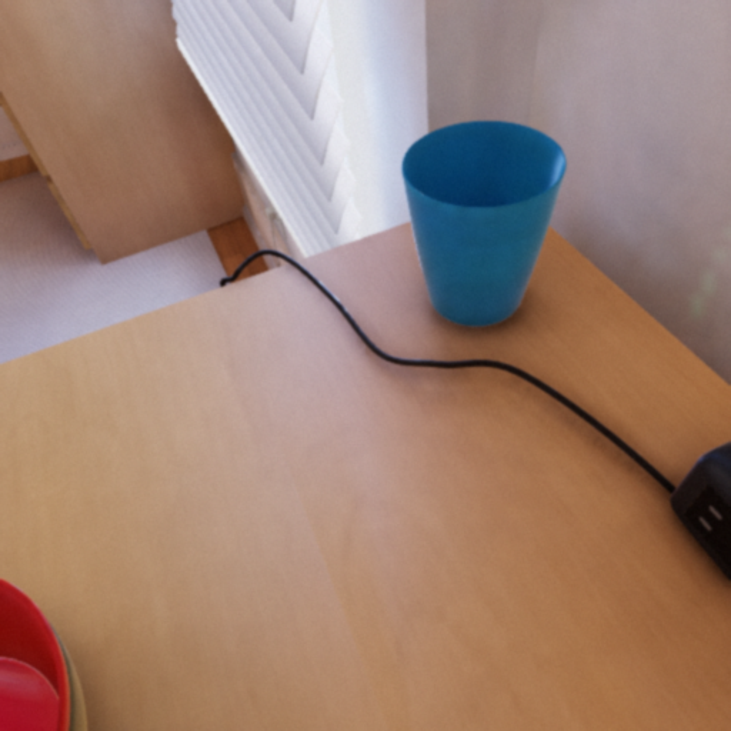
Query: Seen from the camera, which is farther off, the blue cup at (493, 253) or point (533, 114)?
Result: Point (533, 114).
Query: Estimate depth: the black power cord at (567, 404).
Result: 27.0 cm.
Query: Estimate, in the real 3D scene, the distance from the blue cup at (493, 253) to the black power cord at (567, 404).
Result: 7.7 cm.
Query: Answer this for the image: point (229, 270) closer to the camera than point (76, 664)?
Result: No.
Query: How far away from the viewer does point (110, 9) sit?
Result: 130.5 cm.
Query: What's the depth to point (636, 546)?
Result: 24.0 cm.
